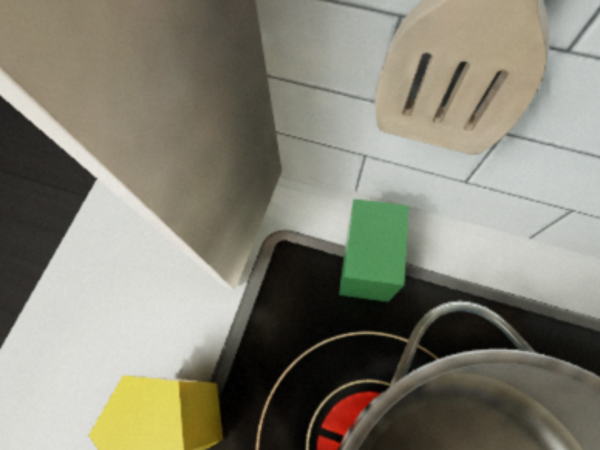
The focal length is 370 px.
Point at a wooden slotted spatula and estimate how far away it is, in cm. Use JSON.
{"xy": [481, 22], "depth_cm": 8.3}
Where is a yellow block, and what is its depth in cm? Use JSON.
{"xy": [133, 441], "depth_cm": 14.0}
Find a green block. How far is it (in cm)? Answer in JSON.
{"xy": [367, 228], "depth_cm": 16.8}
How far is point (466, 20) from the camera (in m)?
0.084
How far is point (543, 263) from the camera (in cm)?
20.1
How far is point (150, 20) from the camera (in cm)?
7.8
